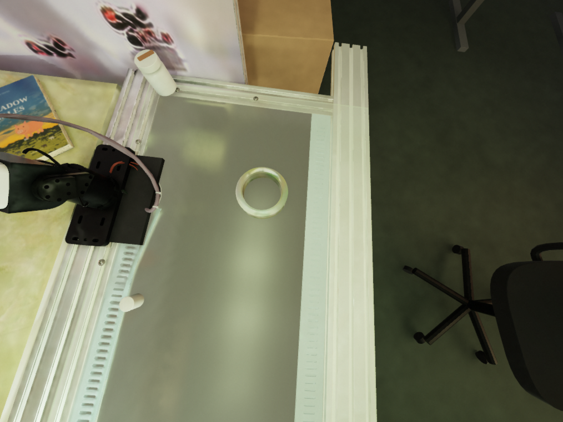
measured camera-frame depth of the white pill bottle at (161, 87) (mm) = 414
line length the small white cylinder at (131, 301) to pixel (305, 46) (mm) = 739
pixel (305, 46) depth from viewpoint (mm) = 542
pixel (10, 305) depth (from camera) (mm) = 328
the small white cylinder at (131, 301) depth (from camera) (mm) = 316
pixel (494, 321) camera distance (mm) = 1115
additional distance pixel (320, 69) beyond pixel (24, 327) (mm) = 287
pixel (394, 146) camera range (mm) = 1356
